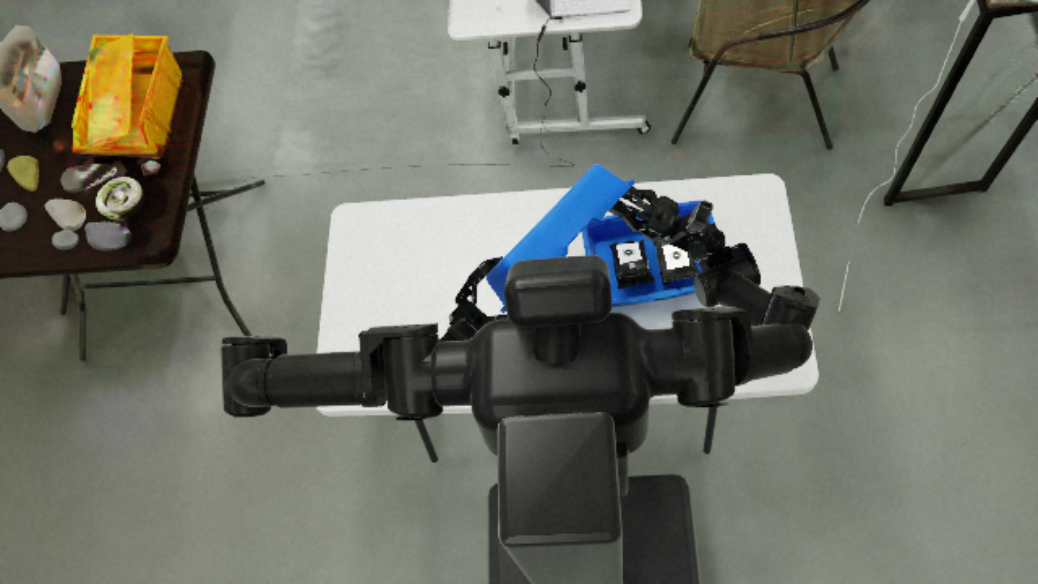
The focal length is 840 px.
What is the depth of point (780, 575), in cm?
245.0
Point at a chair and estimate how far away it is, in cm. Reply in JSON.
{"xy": [727, 33], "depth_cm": 282.0}
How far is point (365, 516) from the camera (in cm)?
266.2
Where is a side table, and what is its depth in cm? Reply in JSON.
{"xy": [159, 242], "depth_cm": 231.6}
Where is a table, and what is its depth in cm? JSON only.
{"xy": [511, 12], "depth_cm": 259.5}
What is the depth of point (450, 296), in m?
2.12
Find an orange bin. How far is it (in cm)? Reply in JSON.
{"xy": [109, 99], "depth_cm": 236.8}
